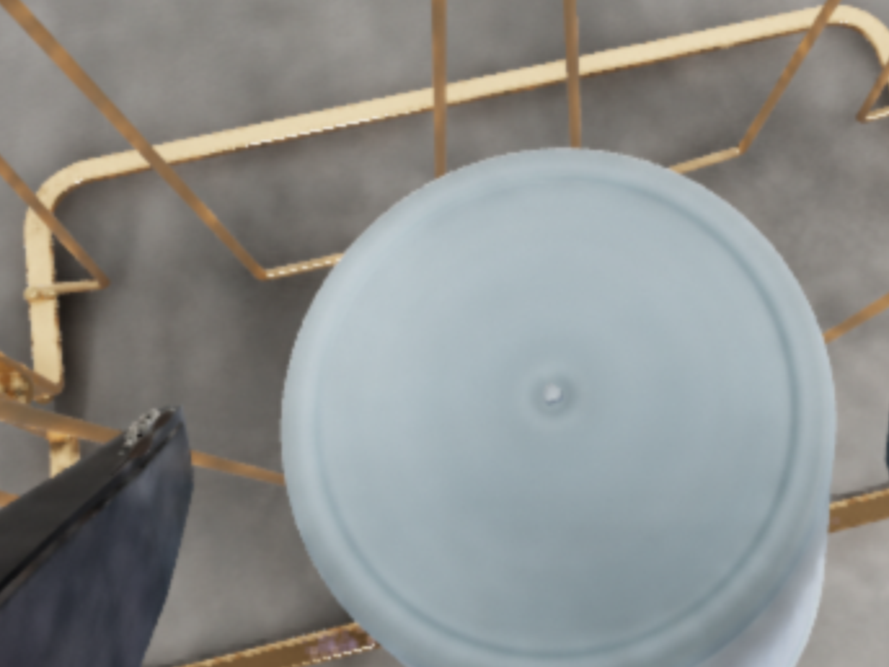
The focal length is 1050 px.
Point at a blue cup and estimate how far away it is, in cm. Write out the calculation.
Position in the image: (567, 451)
Edge pixels: (282, 422), (834, 422)
Apparent span = 834 − 282 = 552 px
Actual span ≈ 5.6 cm
Depth = focal length × actual span ÷ apparent span = 1050 × 5.6 ÷ 552 = 10.7 cm
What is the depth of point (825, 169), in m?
0.278
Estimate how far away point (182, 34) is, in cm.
29.1
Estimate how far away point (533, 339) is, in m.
0.111
